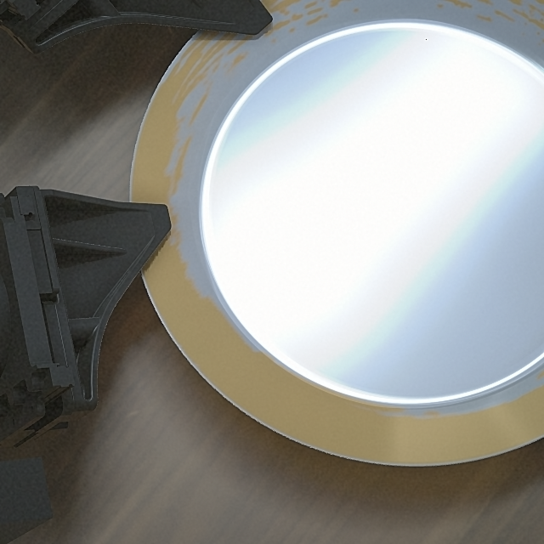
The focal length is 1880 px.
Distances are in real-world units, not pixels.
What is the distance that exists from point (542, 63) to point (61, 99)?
0.237 metres

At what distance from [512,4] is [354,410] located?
21.9 cm

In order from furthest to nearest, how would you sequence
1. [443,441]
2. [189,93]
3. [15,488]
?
[189,93] > [443,441] > [15,488]

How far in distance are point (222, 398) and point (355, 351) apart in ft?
0.224

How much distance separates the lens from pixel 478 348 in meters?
0.871

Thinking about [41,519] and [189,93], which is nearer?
[41,519]

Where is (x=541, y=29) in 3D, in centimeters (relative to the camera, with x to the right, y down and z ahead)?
(13.1, -11.8, 91.8)

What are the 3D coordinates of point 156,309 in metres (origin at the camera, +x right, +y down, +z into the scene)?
(-0.053, 0.017, 0.860)

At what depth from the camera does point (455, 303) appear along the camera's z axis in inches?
34.56

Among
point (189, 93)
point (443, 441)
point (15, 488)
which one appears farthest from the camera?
point (189, 93)

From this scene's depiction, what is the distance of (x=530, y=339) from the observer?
0.872 metres

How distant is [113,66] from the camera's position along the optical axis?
0.934 metres

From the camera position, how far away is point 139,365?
0.893 meters

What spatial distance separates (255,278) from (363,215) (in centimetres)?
6.0

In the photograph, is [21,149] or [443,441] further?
[21,149]

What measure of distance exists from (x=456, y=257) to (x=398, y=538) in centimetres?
13.4

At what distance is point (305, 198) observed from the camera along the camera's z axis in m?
0.895

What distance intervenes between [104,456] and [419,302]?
6.45 inches

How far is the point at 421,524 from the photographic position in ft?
2.840

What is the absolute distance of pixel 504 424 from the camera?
84.9 centimetres

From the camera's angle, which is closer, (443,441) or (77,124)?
(443,441)

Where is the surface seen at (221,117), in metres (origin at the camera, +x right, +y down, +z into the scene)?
(-0.024, -0.074, 0.908)

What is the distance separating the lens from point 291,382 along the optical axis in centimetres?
86.2
